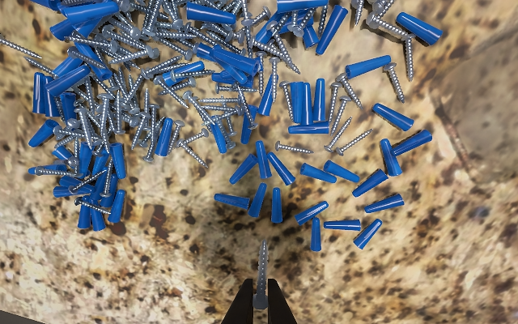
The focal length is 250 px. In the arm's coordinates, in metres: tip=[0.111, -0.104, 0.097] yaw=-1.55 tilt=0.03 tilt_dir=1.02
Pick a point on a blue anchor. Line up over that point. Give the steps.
Blue anchor: pixel (252, 211)
Spot straight below the gripper: (264, 191)
Gap right in the picture ~ -0.009 m
Gap up in the picture ~ -0.016 m
Picture right, in the arm's axes = (cos(yaw), sin(yaw)) = (cos(-1.55), sin(-1.55)) = (0.021, -1.000)
Picture up, in the arm's axes = (-sin(yaw), cos(yaw)) = (1.000, 0.021)
Move = gap right * picture right + gap up * picture up = -0.009 * (0.021, -1.000) + (-0.016) * (1.000, 0.021) = (-0.016, 0.009) m
Target = tip + move = (0.111, -0.104) + (-0.016, 0.009) = (0.095, -0.095) m
Length of the move = sqrt((-0.016)**2 + 0.009**2) = 0.018 m
Lined up already (within 0.02 m)? 0.018 < 0.02, so yes
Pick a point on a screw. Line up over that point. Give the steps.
Screw: pixel (119, 59)
Spot straight below the gripper: (264, 191)
Gap right in the picture ~ -0.091 m
Gap up in the picture ~ 0.096 m
Picture right, in the arm's axes = (cos(yaw), sin(yaw)) = (cos(-1.55), sin(-1.55)) = (0.021, -1.000)
Picture up, in the arm's axes = (-sin(yaw), cos(yaw)) = (1.000, 0.021)
Move = gap right * picture right + gap up * picture up = -0.091 * (0.021, -1.000) + 0.096 * (1.000, 0.021) = (0.094, 0.093) m
Target = tip + move = (0.111, -0.104) + (0.094, 0.093) = (0.205, -0.011) m
Length of the move = sqrt(0.094**2 + 0.093**2) = 0.132 m
Lined up already (within 0.02 m)? 0.132 >= 0.02, so no
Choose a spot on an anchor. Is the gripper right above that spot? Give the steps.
Anchor: pixel (414, 141)
Spot straight below the gripper: (264, 191)
Gap right in the picture ~ 0.105 m
Gap up in the picture ~ 0.042 m
Picture right, in the arm's axes = (cos(yaw), sin(yaw)) = (cos(-1.55), sin(-1.55)) = (0.021, -1.000)
Picture up, in the arm's axes = (-sin(yaw), cos(yaw)) = (1.000, 0.021)
Move = gap right * picture right + gap up * picture up = 0.105 * (0.021, -1.000) + 0.042 * (1.000, 0.021) = (0.044, -0.104) m
Target = tip + move = (0.111, -0.104) + (0.044, -0.104) = (0.155, -0.208) m
Length of the move = sqrt(0.044**2 + (-0.104)**2) = 0.113 m
Lined up (within 0.02 m)? 0.113 >= 0.02, so no
